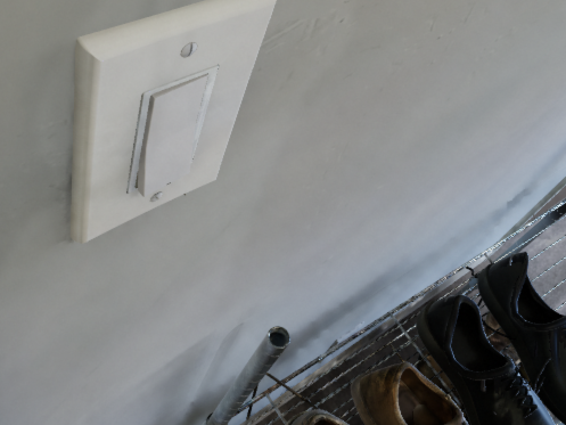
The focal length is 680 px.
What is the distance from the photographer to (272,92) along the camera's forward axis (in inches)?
12.80

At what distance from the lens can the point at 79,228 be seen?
11.82 inches

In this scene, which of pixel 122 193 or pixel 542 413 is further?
pixel 542 413

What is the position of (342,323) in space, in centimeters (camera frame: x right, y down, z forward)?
(10.1, 18.9, 116.5)

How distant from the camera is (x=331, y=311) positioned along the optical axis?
3.275 feet

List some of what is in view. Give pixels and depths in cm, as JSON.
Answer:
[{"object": "black shoe", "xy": [548, 368], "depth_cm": 100.2}, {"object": "white light switch", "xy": [222, 41], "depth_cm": 25.0}, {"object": "light switch rocker", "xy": [169, 140], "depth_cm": 28.0}]

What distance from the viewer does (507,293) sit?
41.25 inches

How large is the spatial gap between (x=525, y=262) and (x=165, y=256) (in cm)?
75.9

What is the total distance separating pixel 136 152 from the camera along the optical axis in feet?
0.899

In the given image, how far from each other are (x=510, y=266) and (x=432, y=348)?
0.180 metres

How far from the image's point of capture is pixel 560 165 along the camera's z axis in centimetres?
135.2

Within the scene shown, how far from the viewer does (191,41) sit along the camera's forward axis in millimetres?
238

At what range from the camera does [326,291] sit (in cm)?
84.2

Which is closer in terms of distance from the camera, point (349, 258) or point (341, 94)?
point (341, 94)

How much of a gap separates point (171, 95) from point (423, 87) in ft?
0.829

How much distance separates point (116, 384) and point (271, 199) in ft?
0.754

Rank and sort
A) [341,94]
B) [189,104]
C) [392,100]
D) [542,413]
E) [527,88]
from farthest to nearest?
[542,413] → [527,88] → [392,100] → [341,94] → [189,104]

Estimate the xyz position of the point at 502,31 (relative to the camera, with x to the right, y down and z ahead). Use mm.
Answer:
(154, -127, 473)
